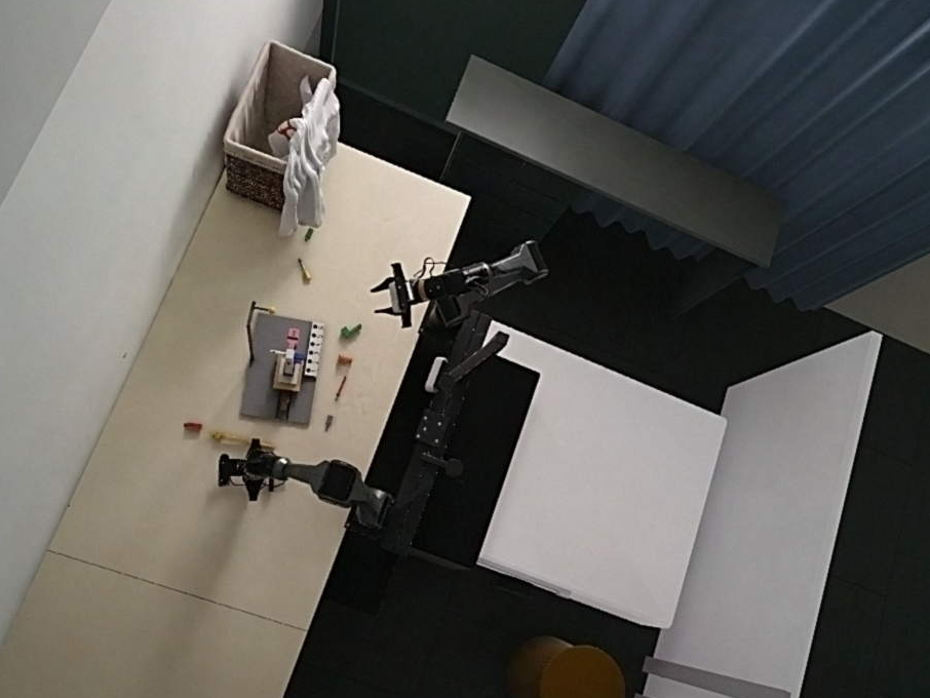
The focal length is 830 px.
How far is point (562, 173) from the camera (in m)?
2.70
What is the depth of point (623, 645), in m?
3.23
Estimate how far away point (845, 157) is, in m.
2.65
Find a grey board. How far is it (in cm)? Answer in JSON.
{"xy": [265, 393], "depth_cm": 233.0}
